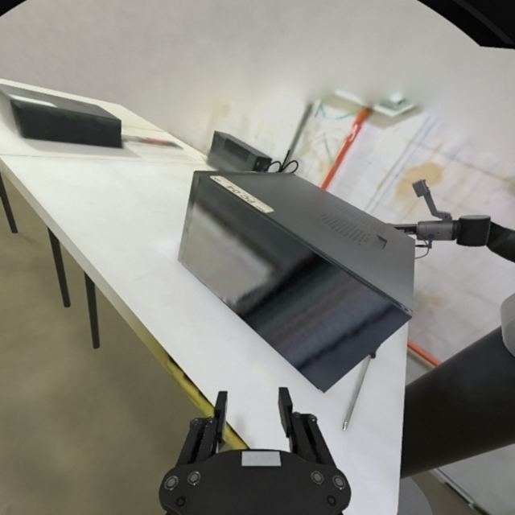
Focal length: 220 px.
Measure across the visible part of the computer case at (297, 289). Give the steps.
Actual span ≈ 33.9 cm
Edge pixels: (196, 170), (360, 362)
Apparent span = √((360 - 196)² + (362 - 170)²) = 253 px
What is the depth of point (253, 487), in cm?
10.2
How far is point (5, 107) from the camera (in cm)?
57.3
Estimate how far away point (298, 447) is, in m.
0.131
